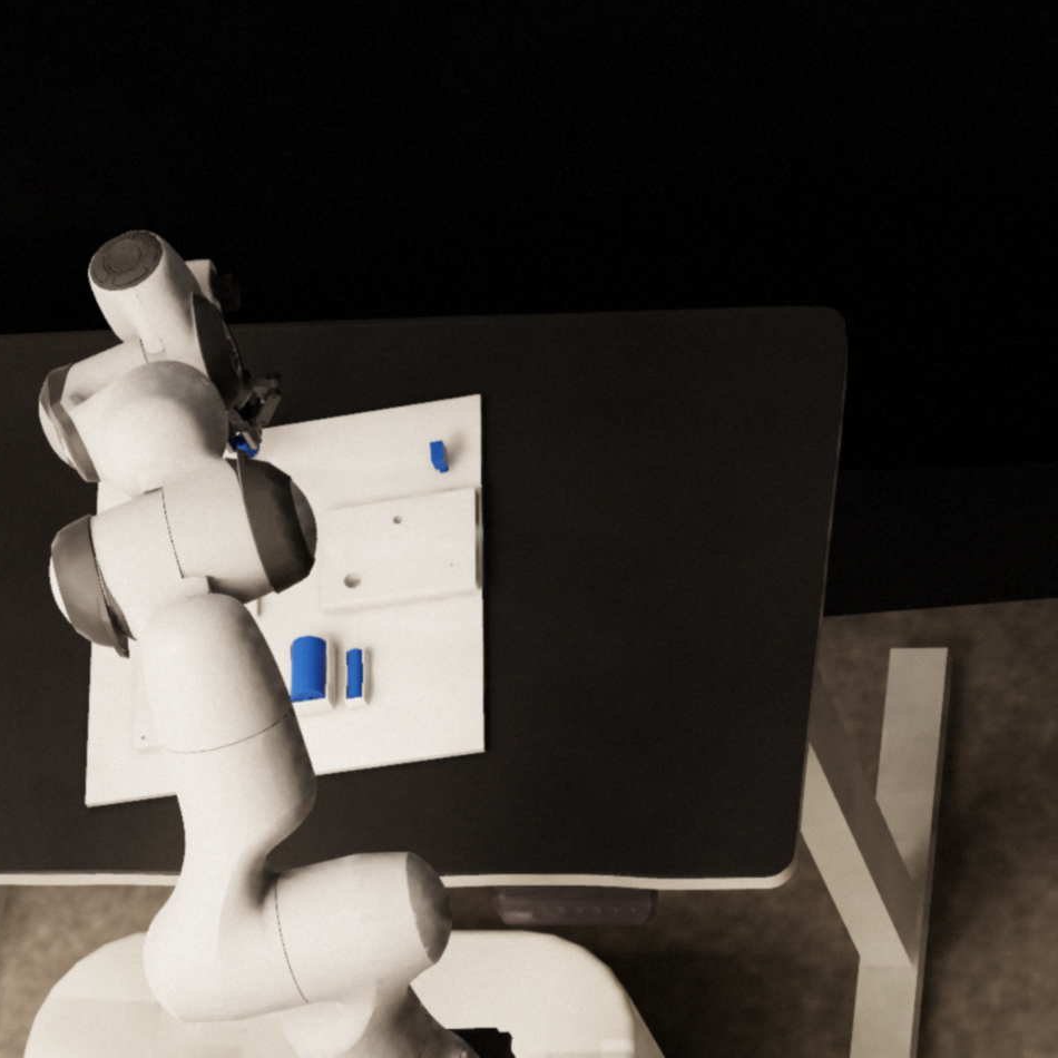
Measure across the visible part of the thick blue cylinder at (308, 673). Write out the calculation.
Real size ≈ 6.2 cm
Edges: (308, 636), (308, 700)
Size in pixels = 700 - 636 = 64 px
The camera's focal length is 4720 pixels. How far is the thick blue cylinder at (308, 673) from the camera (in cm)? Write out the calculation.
Depth = focal length · real size / size in pixels = 4720 · 6.2 / 64 = 457.2 cm
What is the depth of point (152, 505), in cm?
380.6
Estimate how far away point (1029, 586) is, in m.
5.08
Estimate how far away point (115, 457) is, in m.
3.85
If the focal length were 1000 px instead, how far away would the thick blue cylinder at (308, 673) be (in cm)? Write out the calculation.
Depth = focal length · real size / size in pixels = 1000 · 6.2 / 64 = 96.9 cm
